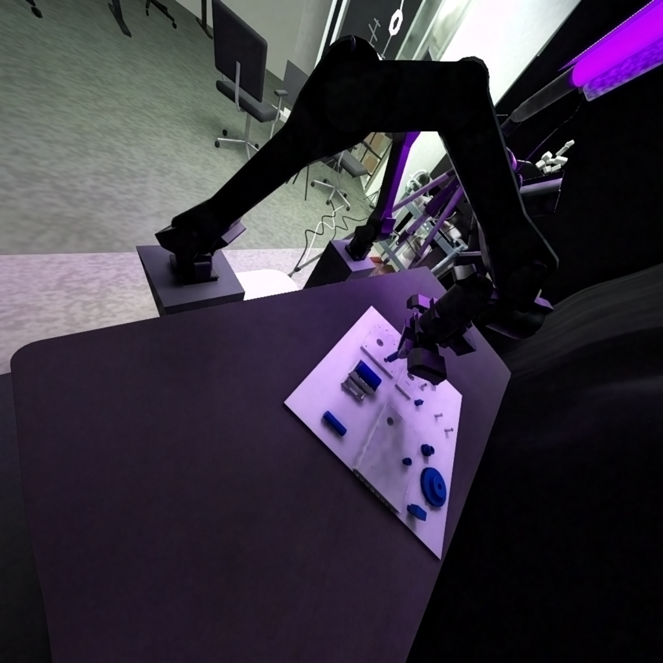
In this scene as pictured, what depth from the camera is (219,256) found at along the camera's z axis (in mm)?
437

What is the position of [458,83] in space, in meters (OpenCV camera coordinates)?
(0.093, -0.182, 0.146)

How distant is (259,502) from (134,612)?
0.13 m

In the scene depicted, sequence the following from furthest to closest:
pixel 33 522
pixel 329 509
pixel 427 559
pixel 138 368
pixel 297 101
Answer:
pixel 427 559, pixel 329 509, pixel 138 368, pixel 33 522, pixel 297 101

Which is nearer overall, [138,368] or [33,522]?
[33,522]

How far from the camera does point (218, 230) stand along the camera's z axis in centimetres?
28.3

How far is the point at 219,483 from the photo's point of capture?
264 millimetres

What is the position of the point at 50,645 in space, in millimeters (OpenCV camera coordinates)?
(-238, 266, 168)

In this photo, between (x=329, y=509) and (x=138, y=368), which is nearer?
(x=138, y=368)

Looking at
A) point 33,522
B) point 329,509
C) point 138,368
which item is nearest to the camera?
point 33,522

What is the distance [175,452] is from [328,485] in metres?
0.23

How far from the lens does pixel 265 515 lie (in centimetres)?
27.0

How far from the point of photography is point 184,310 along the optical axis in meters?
0.37

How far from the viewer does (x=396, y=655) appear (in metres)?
0.27

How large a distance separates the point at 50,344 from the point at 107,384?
0.276 feet

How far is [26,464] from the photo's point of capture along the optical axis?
20.4 cm

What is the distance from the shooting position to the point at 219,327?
362 millimetres

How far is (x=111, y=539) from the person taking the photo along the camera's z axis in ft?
0.68

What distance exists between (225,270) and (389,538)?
58.2cm

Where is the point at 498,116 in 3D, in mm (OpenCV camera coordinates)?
(551, -709, 657)

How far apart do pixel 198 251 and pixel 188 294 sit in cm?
10.0

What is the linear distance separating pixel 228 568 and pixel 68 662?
12.0 centimetres

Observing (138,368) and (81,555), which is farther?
(138,368)
